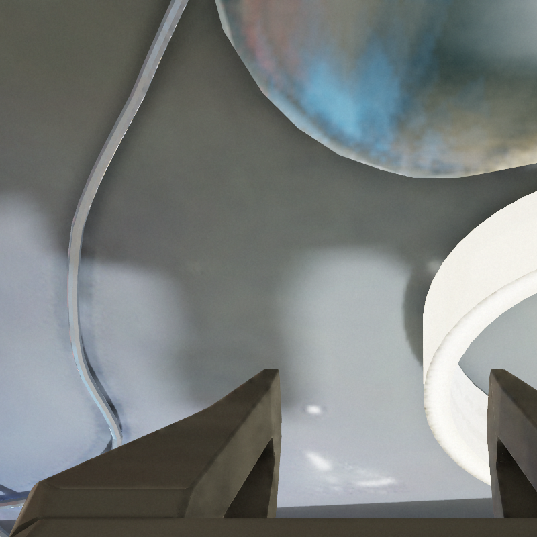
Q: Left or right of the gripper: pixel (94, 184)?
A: Left, that's it.
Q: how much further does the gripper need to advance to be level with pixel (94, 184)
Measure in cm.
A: Around 1.6 cm forward.
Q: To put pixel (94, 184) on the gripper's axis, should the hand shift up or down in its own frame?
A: It's up in the gripper's frame.
